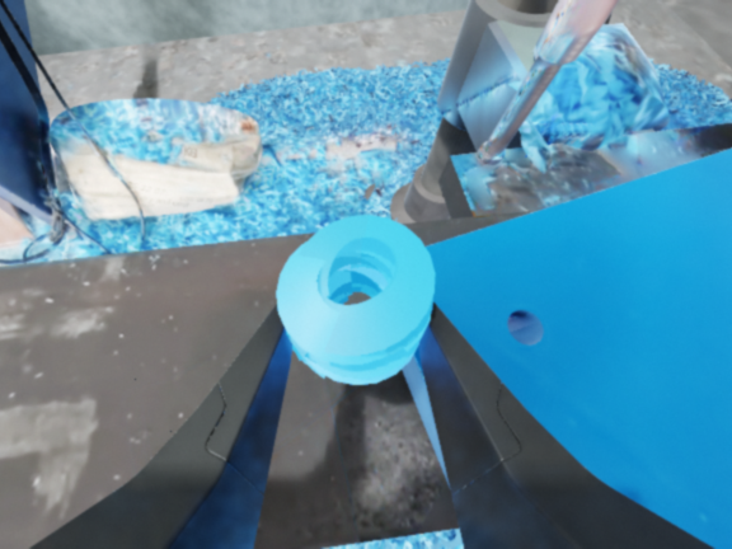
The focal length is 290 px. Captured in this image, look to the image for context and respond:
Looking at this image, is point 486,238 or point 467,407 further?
point 486,238

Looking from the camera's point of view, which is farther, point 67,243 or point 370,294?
point 67,243

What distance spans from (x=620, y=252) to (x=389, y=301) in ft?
0.604

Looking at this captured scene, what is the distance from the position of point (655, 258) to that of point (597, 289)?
45mm

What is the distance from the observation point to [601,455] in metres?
0.144

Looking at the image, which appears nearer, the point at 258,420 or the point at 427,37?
the point at 258,420

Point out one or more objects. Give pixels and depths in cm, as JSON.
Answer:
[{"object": "black cable", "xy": [42, 116], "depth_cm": 56.0}, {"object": "pale beige chunk", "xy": [142, 146], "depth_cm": 65.6}]

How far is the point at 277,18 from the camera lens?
1081 millimetres

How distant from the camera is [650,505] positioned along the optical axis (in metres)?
0.138

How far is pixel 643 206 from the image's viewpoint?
0.202 metres

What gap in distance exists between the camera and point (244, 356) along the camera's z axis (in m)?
0.076

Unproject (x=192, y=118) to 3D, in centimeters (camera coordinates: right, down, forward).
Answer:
(-42.2, -37.3, 66.3)

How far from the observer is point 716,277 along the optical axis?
0.186 m

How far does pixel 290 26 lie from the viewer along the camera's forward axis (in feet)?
3.660

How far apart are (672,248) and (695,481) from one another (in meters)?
0.124

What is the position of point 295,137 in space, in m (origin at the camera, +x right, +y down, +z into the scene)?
(-0.234, -0.434, 0.907)

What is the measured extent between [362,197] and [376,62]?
0.605 meters

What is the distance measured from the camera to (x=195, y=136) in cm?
66.8
